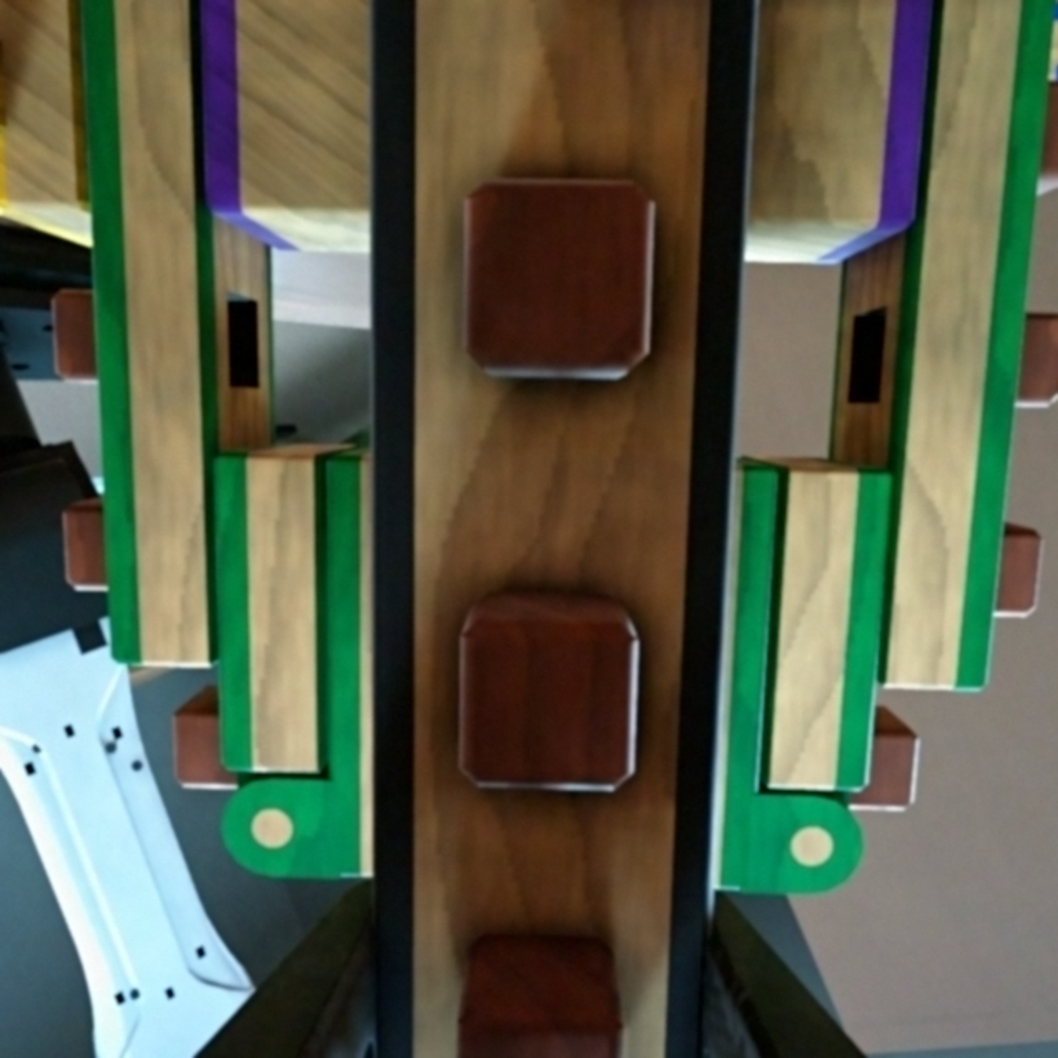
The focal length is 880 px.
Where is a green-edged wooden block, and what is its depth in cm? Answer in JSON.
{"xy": [178, 350], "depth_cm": 12.1}
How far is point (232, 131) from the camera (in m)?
0.117
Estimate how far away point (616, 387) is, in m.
0.074
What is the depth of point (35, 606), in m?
0.335
